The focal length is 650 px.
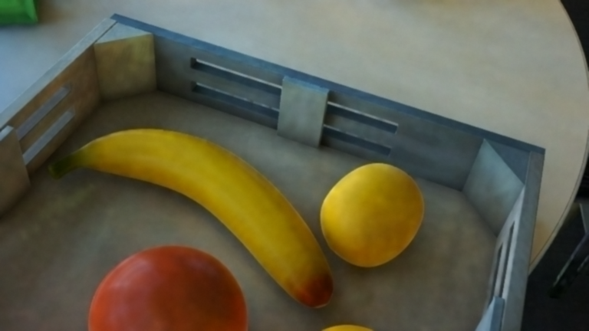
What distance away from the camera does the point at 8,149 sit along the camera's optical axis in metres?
0.363

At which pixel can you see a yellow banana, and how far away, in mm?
(126, 155), 385 mm

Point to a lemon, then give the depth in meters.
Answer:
(393,217), 0.351 meters

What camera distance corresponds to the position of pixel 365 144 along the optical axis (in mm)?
439

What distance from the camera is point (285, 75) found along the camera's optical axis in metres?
0.420

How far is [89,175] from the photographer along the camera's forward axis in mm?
408

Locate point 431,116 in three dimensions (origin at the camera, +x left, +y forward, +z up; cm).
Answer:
(-8.5, 40.6, 3.1)

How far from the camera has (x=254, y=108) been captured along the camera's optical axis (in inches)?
17.87

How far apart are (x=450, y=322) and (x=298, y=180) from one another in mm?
130

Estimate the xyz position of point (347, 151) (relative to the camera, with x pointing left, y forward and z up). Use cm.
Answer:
(-3.6, 44.3, 1.0)

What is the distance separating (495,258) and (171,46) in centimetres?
24.9

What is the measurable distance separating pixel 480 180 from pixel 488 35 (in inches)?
8.51

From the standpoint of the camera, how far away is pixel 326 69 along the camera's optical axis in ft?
1.700

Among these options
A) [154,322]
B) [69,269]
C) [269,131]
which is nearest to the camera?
[154,322]

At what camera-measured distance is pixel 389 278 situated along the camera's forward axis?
376mm

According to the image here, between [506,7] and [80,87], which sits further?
[506,7]

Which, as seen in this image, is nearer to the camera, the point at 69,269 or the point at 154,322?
the point at 154,322

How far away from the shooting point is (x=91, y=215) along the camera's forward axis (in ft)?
1.266

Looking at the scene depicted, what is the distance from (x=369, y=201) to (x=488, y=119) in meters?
0.189
